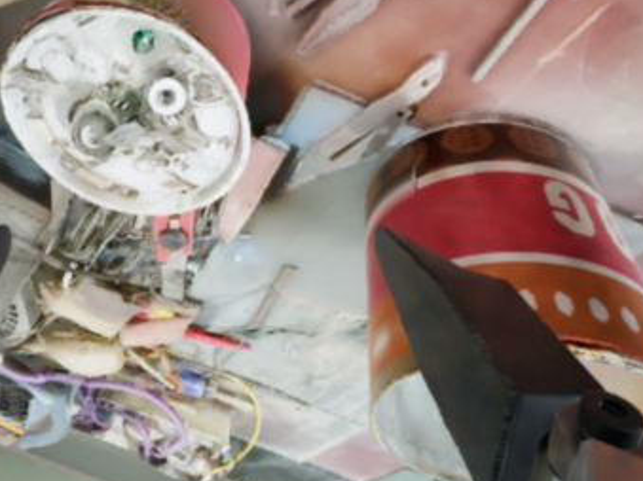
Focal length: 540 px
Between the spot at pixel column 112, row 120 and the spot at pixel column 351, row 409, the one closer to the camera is the spot at pixel column 112, row 120.
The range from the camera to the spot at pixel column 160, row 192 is 31.0 centimeters.
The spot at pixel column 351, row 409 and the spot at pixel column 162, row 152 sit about 45.9 centimeters from each other.
